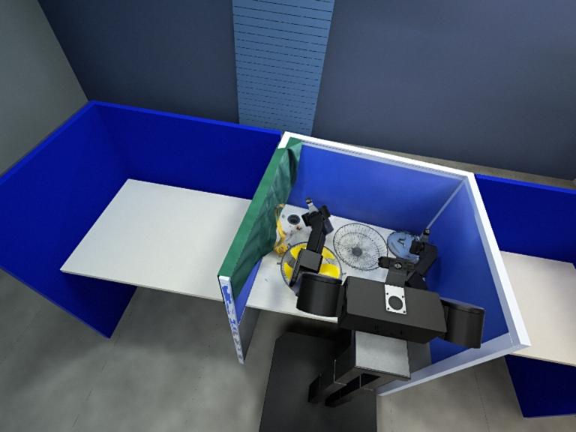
- the camera and the yellow curved strip seen at x=280, y=250 less than 0.9 m apart? Return a boolean.
= false
- the camera and the green cloth seen at x=287, y=165 less than 3 m apart? Return a boolean.
= true
- the camera and pixel x=321, y=318 less than 1 m apart? Return a boolean.
= false
